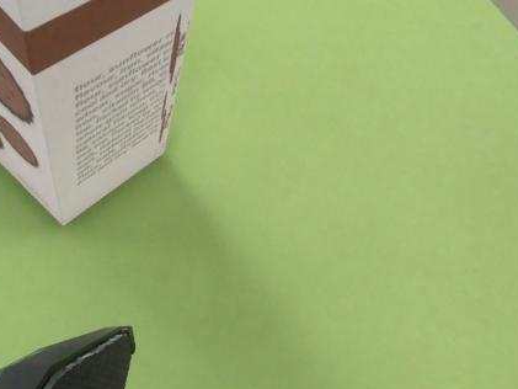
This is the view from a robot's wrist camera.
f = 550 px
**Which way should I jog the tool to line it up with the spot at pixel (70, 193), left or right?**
Confirmed: left.

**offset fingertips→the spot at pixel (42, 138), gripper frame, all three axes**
4.3 inches left, 0.4 inches up and 4.5 inches forward to get there.

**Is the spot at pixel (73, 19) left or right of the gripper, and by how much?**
That's 3.0 inches left.

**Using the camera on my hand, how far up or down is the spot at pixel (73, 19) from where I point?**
Approximately 2.1 inches up.

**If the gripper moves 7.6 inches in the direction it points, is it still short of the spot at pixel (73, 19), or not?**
nope

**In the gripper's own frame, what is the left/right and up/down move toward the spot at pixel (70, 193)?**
The in-plane displacement from the gripper axis to the spot at pixel (70, 193) amounts to 4.8 inches left and 1.1 inches down.

